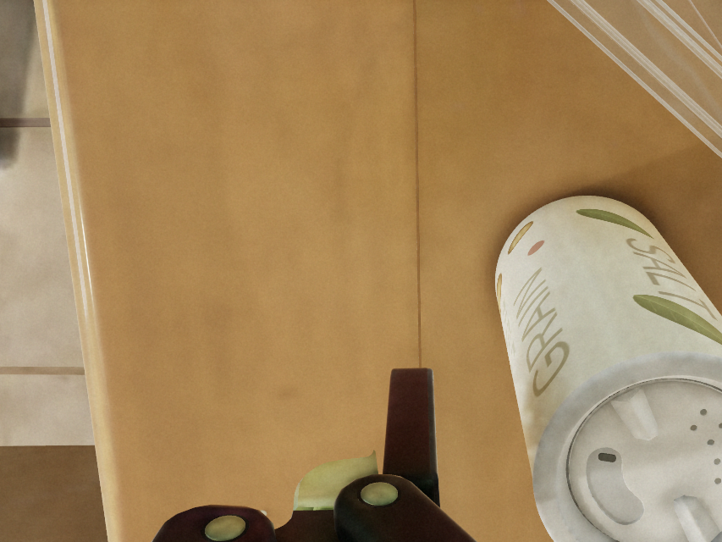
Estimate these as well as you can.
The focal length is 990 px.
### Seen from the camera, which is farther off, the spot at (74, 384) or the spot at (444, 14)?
It's the spot at (74, 384).

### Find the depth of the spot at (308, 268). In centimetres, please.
Looks like 23.7 cm.

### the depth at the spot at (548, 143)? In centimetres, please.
I'd say 22.4 cm.

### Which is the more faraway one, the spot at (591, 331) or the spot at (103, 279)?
The spot at (103, 279) is deeper.

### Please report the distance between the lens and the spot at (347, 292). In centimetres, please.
It's 23.9 cm away.

